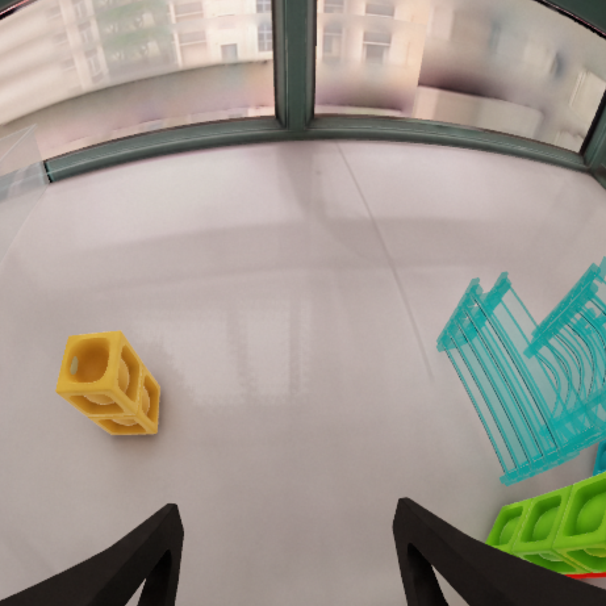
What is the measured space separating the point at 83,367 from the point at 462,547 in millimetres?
235

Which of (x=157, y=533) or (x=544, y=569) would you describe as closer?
(x=544, y=569)

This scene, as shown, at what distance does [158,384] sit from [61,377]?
0.097m

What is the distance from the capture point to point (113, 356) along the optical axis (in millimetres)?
196

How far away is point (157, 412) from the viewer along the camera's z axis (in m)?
0.259

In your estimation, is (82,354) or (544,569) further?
(82,354)

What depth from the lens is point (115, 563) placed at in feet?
0.166

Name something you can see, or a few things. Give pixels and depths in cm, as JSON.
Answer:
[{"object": "yellow cube", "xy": [101, 358], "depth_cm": 20.8}, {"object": "green cube", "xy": [527, 540], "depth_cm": 15.9}]

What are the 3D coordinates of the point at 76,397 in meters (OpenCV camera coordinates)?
(-0.151, 0.060, 0.195)

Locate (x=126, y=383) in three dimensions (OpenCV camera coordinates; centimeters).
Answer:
(-12.0, 5.3, 21.5)

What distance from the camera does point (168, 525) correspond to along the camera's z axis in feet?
0.258

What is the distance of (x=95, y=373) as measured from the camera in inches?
7.96

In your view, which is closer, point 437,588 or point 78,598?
point 78,598

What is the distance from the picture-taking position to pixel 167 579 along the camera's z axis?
0.070 metres

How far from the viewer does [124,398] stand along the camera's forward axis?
199mm

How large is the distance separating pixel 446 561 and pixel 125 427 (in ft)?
0.855

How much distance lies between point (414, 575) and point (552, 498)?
0.163m

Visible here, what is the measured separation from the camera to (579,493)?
0.454ft
